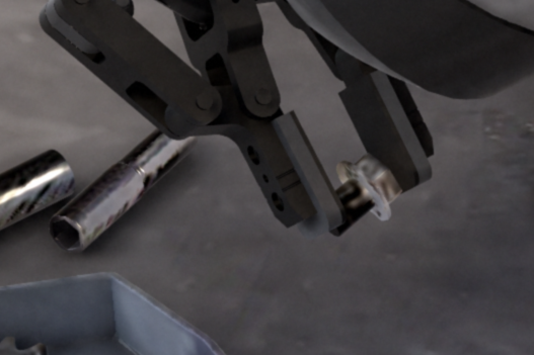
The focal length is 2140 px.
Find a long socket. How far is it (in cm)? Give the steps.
Position in the image: (117, 179)
Endpoints: (107, 169), (136, 201)
Apparent size = sqrt((136 - 107)**2 + (201 - 169)**2) = 43 px
Real size ~ 1.6 cm
Depth = focal length * real size / apparent size = 2140 * 1.6 / 43 = 79.6 cm
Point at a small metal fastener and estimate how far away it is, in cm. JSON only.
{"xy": [366, 191], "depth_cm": 66.1}
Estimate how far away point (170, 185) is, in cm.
81.2
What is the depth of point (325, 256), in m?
0.770
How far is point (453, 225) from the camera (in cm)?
78.2
